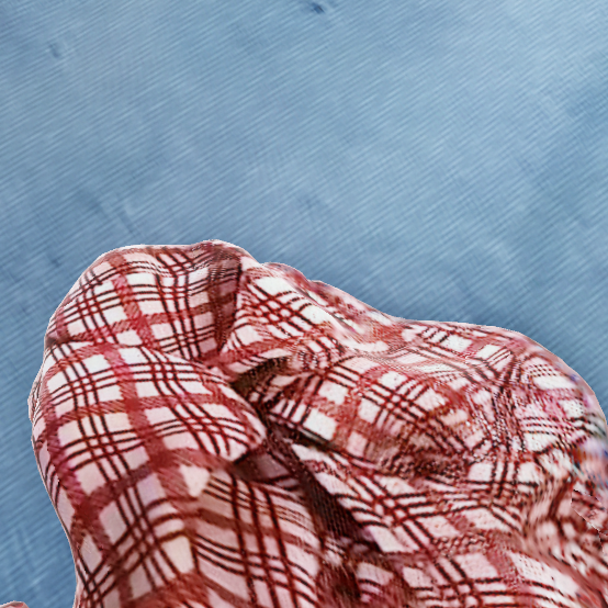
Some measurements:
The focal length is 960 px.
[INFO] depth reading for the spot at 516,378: 13.7 cm.
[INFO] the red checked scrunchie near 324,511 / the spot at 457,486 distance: 1.8 cm.
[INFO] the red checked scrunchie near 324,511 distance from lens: 12.3 cm.
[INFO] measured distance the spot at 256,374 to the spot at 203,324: 1.0 cm.
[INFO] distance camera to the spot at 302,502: 12.2 cm.
